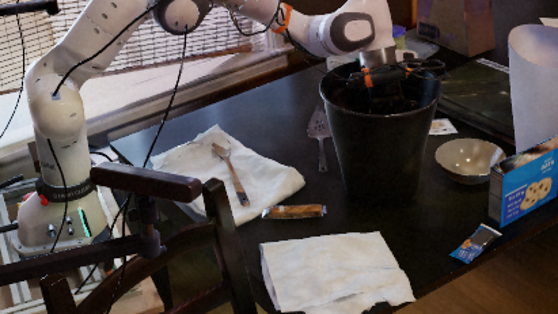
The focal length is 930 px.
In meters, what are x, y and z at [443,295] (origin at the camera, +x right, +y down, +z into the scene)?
(0.531, 0.448, 3.049)

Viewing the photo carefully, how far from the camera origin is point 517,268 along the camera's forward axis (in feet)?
10.321

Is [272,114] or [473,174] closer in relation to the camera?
[473,174]

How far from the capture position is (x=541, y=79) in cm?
208.7

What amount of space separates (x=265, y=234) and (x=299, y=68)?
1526mm

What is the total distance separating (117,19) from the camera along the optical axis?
1.855m

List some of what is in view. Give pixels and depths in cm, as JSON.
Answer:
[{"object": "blue snack bar box", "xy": [515, 184], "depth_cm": 206.4}, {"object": "dark brown chair", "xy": [197, 238], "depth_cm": 178.1}, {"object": "beige bowl", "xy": [475, 159], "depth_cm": 230.3}, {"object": "white cloth", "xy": [330, 298], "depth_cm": 187.7}, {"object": "white translucent bin", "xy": [547, 71], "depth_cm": 206.5}, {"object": "brown paper bag", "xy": [466, 12], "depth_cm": 272.2}]

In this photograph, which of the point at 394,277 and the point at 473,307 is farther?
the point at 473,307

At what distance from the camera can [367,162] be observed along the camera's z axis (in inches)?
82.97

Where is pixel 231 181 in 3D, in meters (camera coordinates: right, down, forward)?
(-0.117, 0.060, 2.293)

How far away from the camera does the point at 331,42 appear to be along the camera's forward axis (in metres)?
2.036

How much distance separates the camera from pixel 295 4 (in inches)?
134.28

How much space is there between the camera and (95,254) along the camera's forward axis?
4.522 feet

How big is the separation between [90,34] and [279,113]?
827 millimetres

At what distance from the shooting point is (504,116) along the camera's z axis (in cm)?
246.2

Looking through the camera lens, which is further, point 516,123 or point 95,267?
point 516,123

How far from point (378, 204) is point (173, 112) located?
1.289 meters

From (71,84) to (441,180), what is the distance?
3.022 ft
